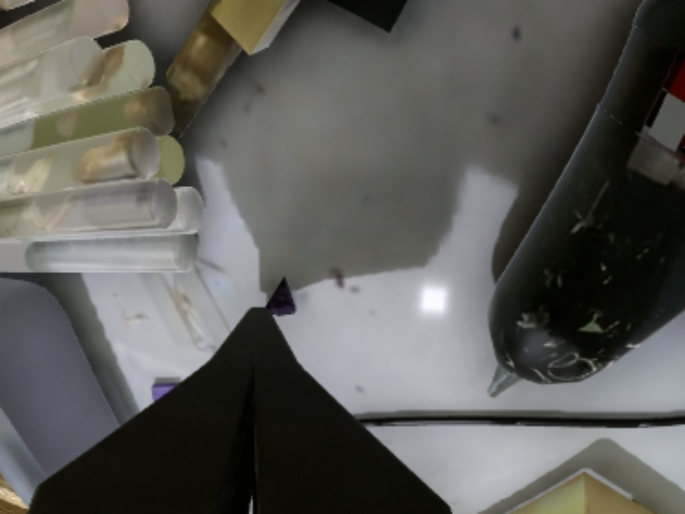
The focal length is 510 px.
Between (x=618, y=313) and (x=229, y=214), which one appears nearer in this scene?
(x=618, y=313)

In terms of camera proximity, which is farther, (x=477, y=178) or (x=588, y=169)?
(x=477, y=178)

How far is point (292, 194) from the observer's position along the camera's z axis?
0.360 feet

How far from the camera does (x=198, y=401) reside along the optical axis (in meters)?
0.065

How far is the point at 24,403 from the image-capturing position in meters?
0.122

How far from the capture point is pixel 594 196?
0.076 meters

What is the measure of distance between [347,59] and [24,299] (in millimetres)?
119

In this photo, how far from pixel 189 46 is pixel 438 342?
0.088m

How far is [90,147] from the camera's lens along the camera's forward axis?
0.091m

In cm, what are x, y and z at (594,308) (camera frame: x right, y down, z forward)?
(4.6, 0.9, 8.4)

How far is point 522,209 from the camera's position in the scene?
0.100 m

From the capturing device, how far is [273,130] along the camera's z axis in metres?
0.103

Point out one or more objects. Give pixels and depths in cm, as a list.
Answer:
- black hot glue gun (643, 196): 7.2 cm
- glue stick (37, 75): 8.2 cm

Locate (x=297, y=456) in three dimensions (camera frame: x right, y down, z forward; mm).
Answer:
(-4, 23, 54)

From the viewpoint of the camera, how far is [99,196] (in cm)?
9.7

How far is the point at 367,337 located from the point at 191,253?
48 millimetres

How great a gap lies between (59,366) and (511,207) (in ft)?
0.454

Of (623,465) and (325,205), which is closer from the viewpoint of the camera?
(325,205)
